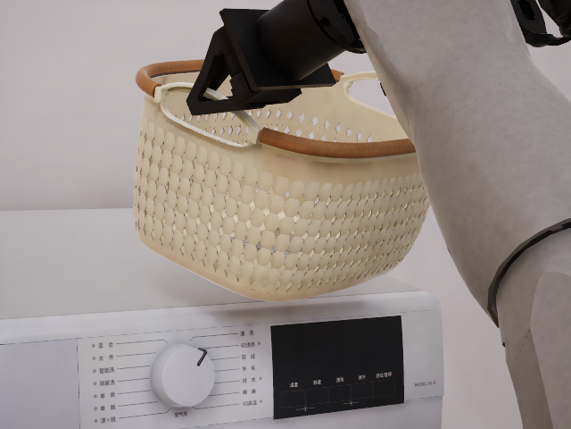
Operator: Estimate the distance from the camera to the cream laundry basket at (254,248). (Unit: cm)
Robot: about 105.0 centimeters
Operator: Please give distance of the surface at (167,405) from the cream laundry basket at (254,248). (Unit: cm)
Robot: about 17.6 centimeters
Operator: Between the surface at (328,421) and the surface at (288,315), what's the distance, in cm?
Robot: about 11.1 centimeters
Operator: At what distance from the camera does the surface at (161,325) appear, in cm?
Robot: about 112.4 centimeters
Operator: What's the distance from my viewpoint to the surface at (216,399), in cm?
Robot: about 114.9 centimeters
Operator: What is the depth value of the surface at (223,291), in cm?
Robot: about 123.2 centimeters
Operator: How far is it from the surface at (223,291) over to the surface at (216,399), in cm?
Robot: about 12.4 centimeters
